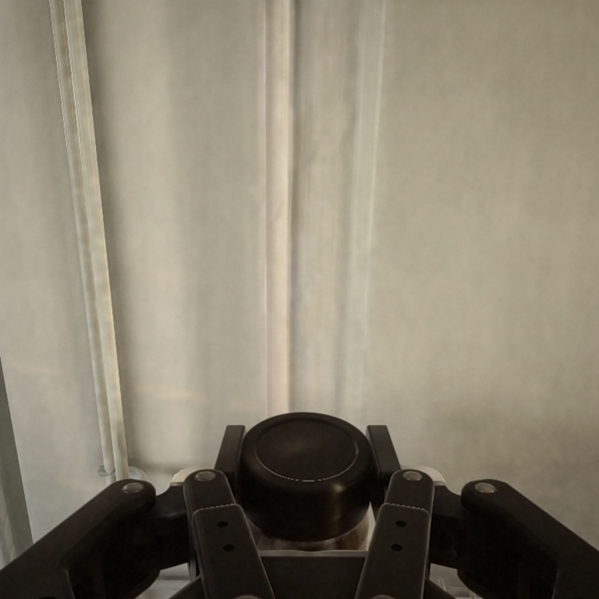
Question: The spot at pixel (245, 450) closer than the spot at pixel (37, 551)?
Options: No | Yes
Answer: No

Question: The spot at pixel (451, 436) closer than the spot at pixel (409, 598)?
Options: No | Yes
Answer: No

Question: What depth would a depth sensor at the camera report for the spot at pixel (4, 177)?
Options: 13.1 cm | 21.4 cm | 34.8 cm
Answer: 21.4 cm

Question: Give me the depth of the spot at pixel (103, 114).
Options: 20.6 cm | 13.5 cm | 31.3 cm | 8.9 cm
Answer: 20.6 cm

Question: What depth does the camera see the spot at pixel (361, 196) at?
Options: 14.3 cm | 22.1 cm | 34.1 cm | 52.7 cm
Answer: 22.1 cm

